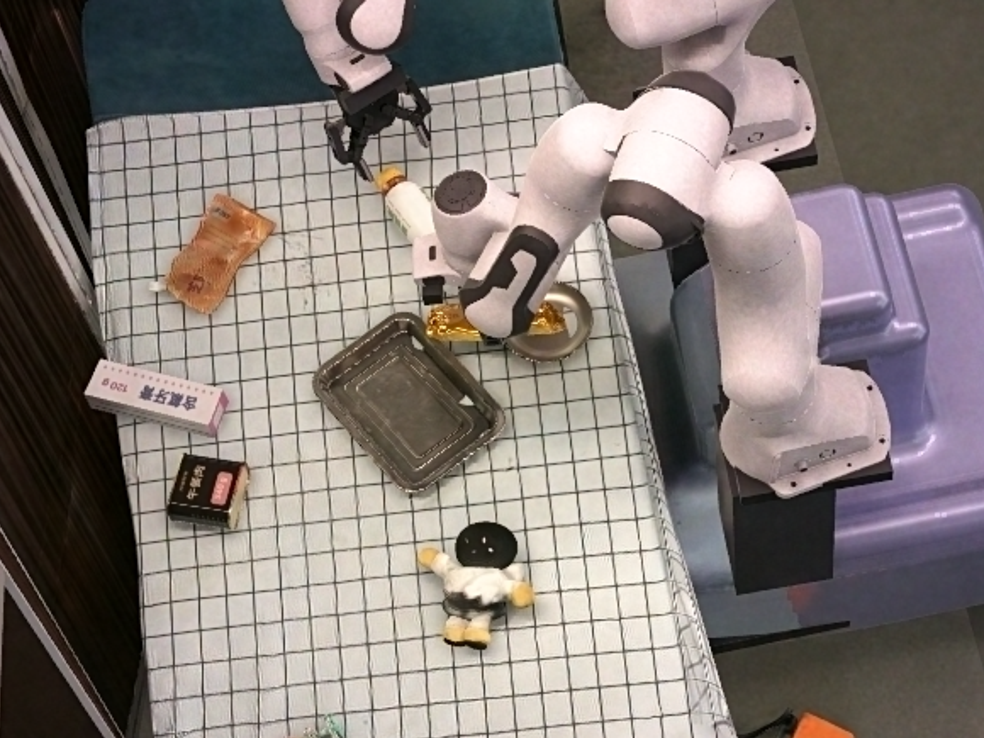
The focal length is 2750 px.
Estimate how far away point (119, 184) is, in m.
3.953
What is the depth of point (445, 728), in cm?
353.6
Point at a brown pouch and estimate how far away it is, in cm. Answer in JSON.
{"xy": [195, 285], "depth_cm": 385.7}
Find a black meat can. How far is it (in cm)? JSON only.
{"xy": [194, 491], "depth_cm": 366.9}
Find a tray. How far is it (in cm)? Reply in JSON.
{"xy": [374, 401], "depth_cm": 375.9}
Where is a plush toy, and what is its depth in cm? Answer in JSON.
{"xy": [487, 560], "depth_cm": 357.3}
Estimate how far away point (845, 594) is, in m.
4.063
